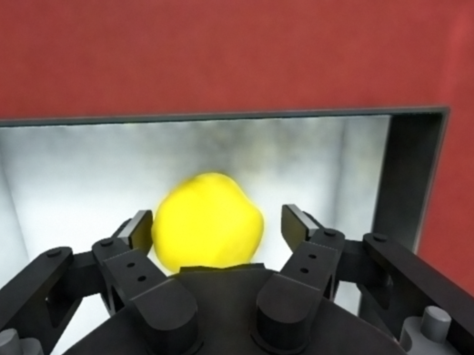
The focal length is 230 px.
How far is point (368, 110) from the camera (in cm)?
9.5
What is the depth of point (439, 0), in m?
0.150
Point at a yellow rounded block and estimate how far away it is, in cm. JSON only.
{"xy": [212, 202], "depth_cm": 12.0}
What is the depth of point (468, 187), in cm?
18.5
